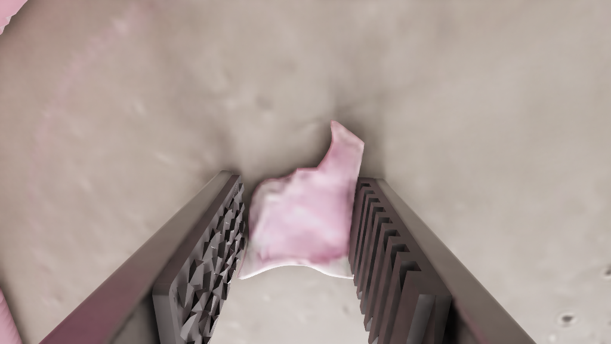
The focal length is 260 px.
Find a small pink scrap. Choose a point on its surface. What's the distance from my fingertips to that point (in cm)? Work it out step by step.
Where the fingertips would meet: at (300, 215), depth ~ 7.1 cm
Small pink scrap: at (295, 221), depth ~ 6.9 cm
Forward = object depth - fingertip depth = 6.9 - 7.1 = -0.2 cm
Right of the fingertips ~ -0.1 cm
Down from the fingertips ~ 0.1 cm
Straight-line distance = sqrt(forward**2 + right**2 + down**2) = sqrt((-0.2)**2 + (-0.1)**2 + 0.1**2) = 0.2 cm
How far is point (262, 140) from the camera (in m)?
0.064
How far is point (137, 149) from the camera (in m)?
0.064
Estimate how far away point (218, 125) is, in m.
0.062
